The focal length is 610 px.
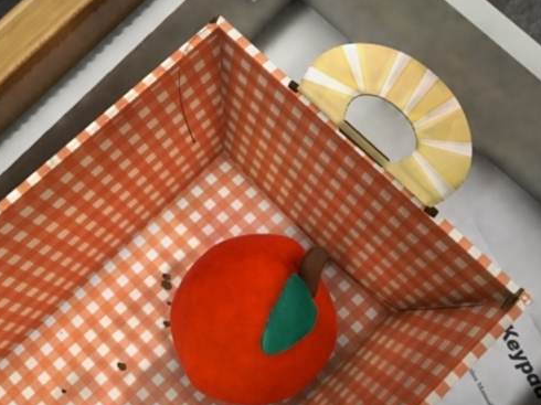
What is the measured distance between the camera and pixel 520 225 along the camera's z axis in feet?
1.15

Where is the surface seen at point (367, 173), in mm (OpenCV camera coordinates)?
(41, -12, 258)

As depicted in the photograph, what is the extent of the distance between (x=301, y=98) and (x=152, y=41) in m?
0.07

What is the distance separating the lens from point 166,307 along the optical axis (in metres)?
0.33

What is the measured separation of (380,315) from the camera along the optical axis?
0.32 m

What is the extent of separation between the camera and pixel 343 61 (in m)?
0.26

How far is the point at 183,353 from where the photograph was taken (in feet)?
0.91

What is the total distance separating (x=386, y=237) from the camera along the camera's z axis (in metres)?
0.28

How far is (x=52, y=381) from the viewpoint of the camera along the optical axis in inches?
12.53

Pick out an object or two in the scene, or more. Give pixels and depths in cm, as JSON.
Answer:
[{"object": "red plush toy", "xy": [227, 349], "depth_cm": 25.3}]

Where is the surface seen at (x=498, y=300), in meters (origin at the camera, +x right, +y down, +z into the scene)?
(0.095, 0.041, 0.248)

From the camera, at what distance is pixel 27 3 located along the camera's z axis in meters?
0.24
